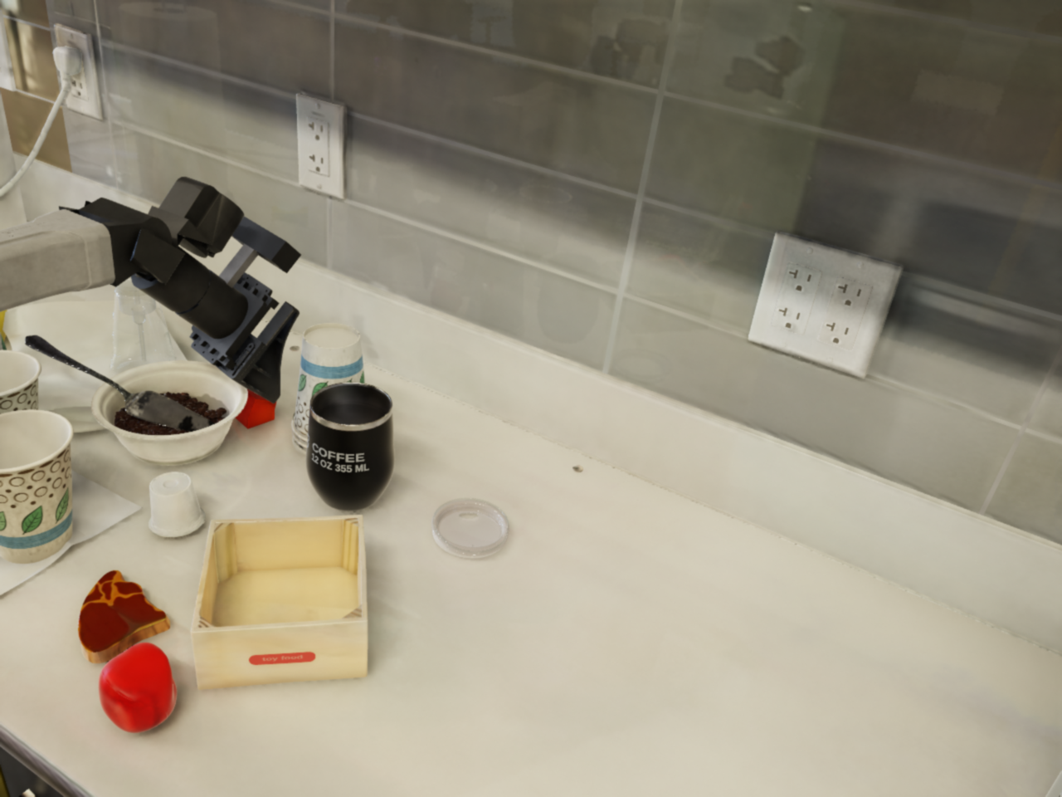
- Can you see whether the white bowl at (153,378) or the white napkin at (88,513) is farther from the camera?
= white bowl
- Do you know how wide the clear tumbler lid is, in centimeters? Digits only.
= 8
- Ignore everything else; how wide is the black tumbler at (351,442), in centimeters? Digits only.
= 9
- How broad is the wooden box, in centimeters? Digits only.
= 13
- The small white pod cup at (180,516) width, in centimeters? Digits only.
= 4
- How long does the black tumbler at (351,442) measure from end to end, in centimeters? Digits only.
= 13
